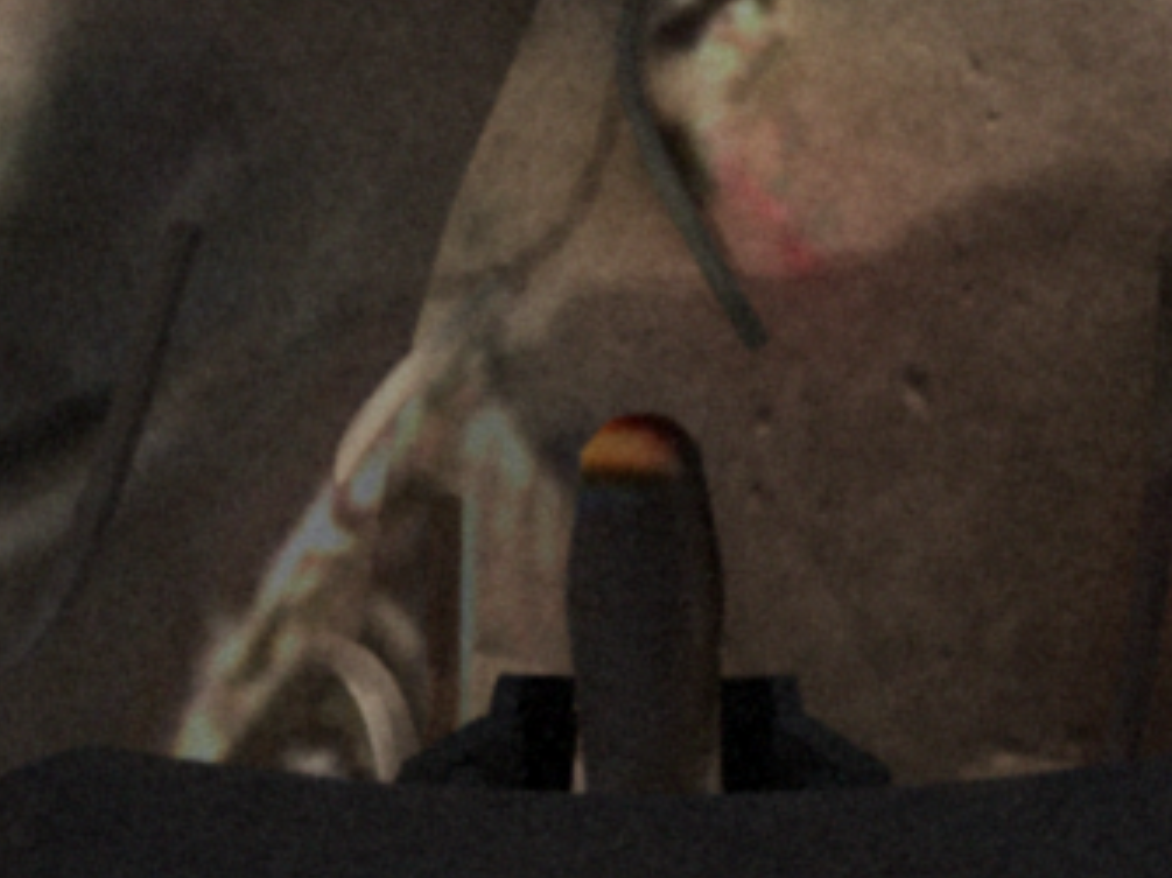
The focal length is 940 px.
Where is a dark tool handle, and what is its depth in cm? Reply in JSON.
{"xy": [624, 554], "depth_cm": 17.0}
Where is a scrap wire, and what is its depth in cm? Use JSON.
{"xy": [627, 54], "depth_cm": 24.1}
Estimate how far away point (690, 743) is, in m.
0.164
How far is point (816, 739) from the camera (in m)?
0.150
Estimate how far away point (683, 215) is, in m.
0.220
